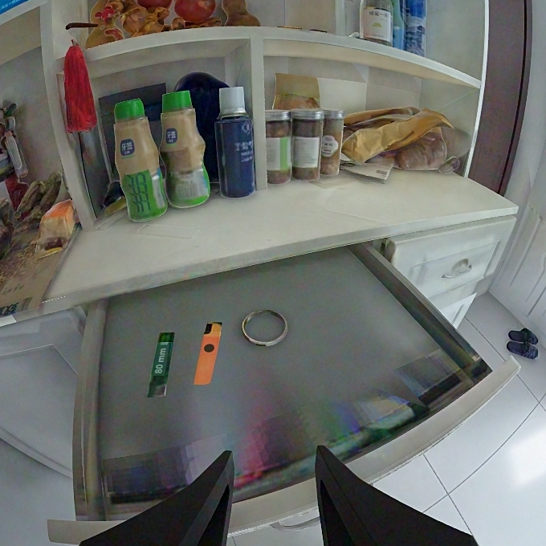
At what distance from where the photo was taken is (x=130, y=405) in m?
0.211

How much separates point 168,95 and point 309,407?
0.384 meters

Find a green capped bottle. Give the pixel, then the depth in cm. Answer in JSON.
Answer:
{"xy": [186, 164], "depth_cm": 34.1}

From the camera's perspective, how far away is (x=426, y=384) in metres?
0.217

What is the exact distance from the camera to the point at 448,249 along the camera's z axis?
1.310 ft

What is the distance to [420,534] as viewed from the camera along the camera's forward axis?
0.105 feet

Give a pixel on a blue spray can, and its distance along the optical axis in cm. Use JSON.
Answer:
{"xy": [235, 158], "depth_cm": 36.4}

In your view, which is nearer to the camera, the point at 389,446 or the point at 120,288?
the point at 389,446

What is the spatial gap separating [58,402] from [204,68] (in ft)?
2.166

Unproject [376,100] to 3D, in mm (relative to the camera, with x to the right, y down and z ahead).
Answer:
(262, -439, 580)

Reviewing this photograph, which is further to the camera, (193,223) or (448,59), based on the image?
(448,59)

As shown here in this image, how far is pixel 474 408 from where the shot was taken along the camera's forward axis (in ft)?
0.517

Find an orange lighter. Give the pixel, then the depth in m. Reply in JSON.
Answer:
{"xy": [206, 352], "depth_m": 0.262}

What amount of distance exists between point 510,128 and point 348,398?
134.1 centimetres

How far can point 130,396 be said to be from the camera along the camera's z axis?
0.219m

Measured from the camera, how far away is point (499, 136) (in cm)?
78.7

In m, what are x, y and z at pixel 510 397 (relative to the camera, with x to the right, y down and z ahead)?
(1.227, 0.630, 0.962)

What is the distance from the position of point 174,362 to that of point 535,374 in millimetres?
1869

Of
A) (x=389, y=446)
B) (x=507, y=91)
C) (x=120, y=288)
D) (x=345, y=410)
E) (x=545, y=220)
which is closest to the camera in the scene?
(x=389, y=446)

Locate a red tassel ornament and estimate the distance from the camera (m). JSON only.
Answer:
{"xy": [87, 121], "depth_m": 0.256}

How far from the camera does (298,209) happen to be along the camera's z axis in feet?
1.205
